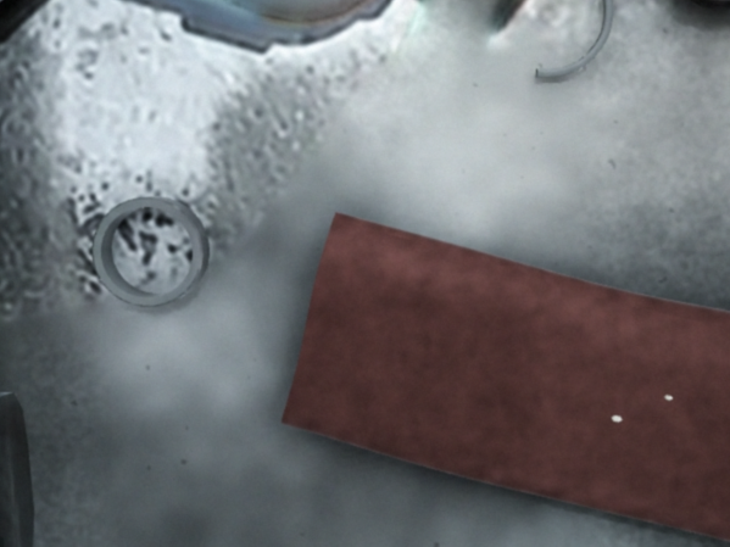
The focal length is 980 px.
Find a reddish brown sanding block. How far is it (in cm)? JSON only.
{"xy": [617, 389], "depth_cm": 17.8}
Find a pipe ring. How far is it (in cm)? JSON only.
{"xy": [195, 224], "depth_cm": 19.4}
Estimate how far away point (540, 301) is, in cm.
17.9
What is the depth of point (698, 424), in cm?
17.7
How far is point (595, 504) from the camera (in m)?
0.182
